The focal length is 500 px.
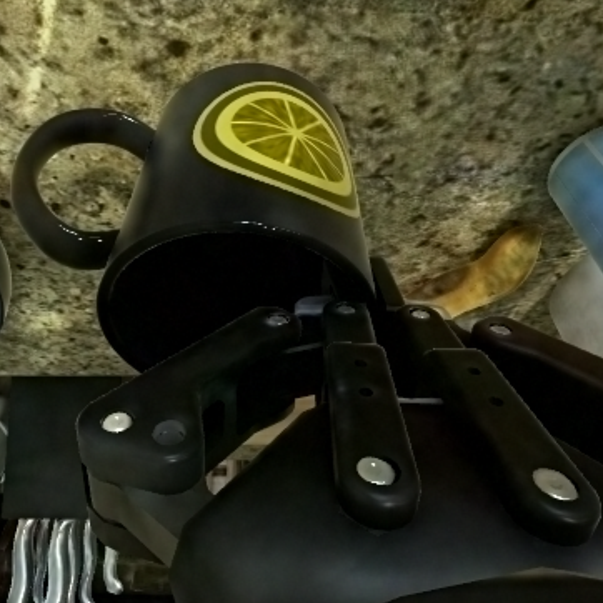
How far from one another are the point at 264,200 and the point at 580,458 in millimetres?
83

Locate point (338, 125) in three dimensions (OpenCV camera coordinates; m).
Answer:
(0.012, -0.069, 0.187)

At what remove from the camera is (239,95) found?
16.0cm

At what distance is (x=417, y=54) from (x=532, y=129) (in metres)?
0.09

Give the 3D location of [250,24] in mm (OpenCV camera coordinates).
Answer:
(-30, -153, 256)

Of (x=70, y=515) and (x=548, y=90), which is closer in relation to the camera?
(x=548, y=90)

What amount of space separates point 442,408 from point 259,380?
0.146 feet

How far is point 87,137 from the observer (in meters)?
0.17

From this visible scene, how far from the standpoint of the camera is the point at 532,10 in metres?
0.27

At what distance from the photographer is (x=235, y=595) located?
0.215 ft

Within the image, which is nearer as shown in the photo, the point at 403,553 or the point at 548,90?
the point at 403,553

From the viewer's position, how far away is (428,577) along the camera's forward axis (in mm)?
71

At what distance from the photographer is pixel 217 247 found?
22.2 centimetres

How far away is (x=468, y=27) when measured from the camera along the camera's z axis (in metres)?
0.27

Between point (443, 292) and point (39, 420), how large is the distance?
17.97 inches

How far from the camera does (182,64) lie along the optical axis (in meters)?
0.27
